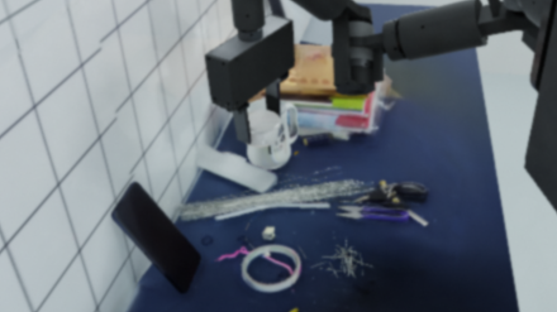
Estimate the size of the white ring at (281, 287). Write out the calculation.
Physical size ≈ 8.9 cm
Edges: (241, 268), (301, 268)
Size in pixels = 301 - 241 = 60 px
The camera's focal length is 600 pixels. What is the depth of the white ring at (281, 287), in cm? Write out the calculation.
Depth = focal length * physical size / size in pixels = 600 * 8.9 / 60 = 89.0 cm
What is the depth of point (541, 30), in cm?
64.7
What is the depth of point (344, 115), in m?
1.181
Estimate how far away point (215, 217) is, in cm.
100.3
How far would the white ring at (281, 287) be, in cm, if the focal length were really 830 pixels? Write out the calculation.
Depth = focal length * physical size / size in pixels = 830 * 8.9 / 60 = 123.1 cm
